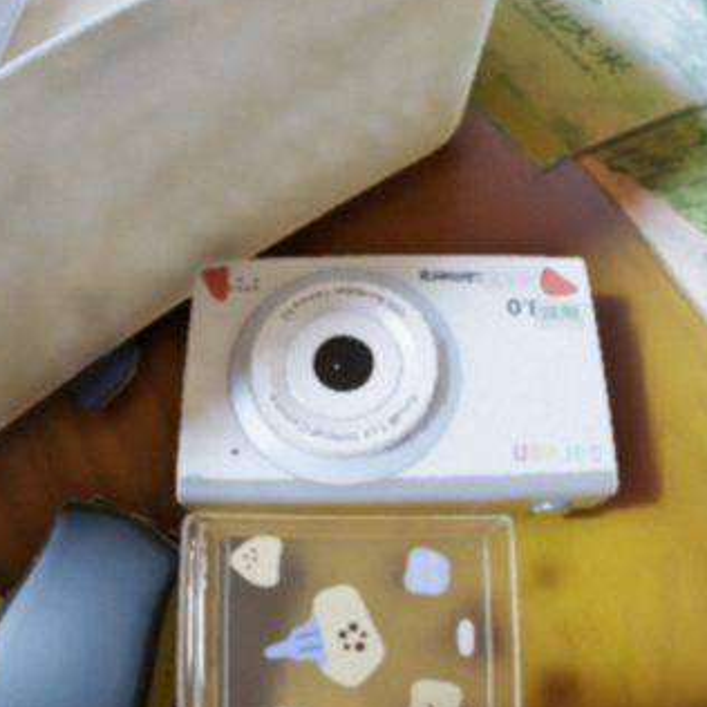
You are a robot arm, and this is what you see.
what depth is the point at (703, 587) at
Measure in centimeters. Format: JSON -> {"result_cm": 13.1}
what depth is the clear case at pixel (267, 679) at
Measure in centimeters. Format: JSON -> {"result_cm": 10.1}
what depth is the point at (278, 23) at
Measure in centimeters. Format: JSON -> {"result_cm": 10.2}
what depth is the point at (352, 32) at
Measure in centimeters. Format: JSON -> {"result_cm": 11.5}
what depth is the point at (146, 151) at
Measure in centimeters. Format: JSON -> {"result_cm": 10.8}
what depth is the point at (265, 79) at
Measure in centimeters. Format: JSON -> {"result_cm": 11.2}
